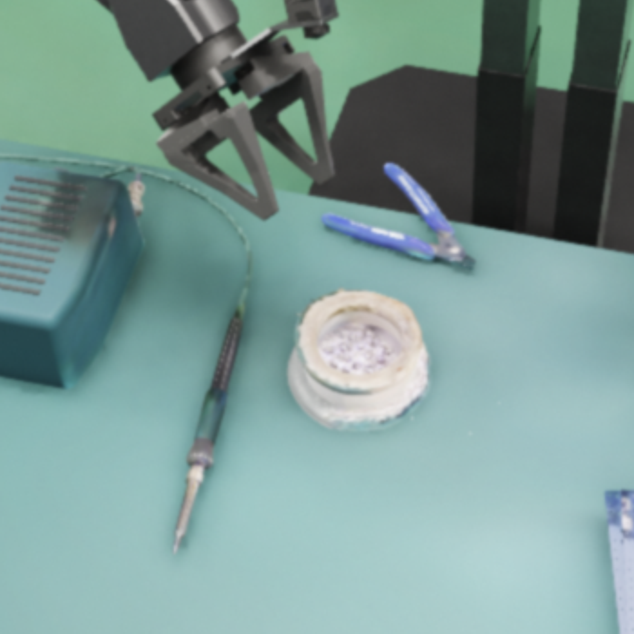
I want to know how far the teal box at column 55, row 278 is from the beige round container at column 332, row 323. Give it in metres. Round it. Answer: 0.2m
Give me the depth of the blue handled cutting pliers at column 354, row 229. Give it in metres. Round it. Answer: 1.3m
Estimate the true distance between point column 113, row 448 and point column 613, row 388. Give it in metres. Round it. Answer: 0.4m
How far does the camera sit from point column 605, row 279, in metres? Round it. Answer: 1.3m
Compute the depth of the beige round container at column 332, row 323 in camera coordinates. Give it in metres. Round it. Answer: 1.3m
Which of these two is further from the camera: point column 113, row 448, point column 238, row 40? Answer: Point column 113, row 448
Compute the depth of the teal box at column 55, row 278 in camera coordinates. Give it in metres. Round it. Answer: 1.2m
